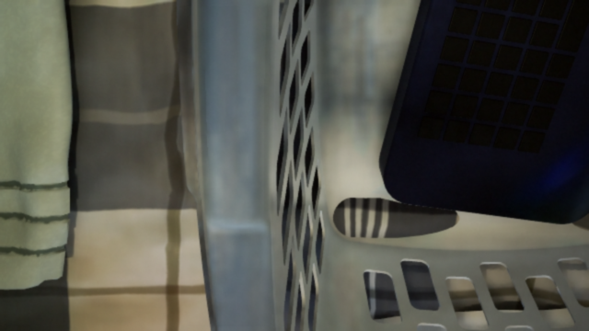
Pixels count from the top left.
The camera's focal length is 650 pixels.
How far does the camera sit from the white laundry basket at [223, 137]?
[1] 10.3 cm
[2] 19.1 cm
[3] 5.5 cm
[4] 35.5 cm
2
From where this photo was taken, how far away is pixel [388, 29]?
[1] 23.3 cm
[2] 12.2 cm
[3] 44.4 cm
3
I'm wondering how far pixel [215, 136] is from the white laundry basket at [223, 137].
0.2 cm
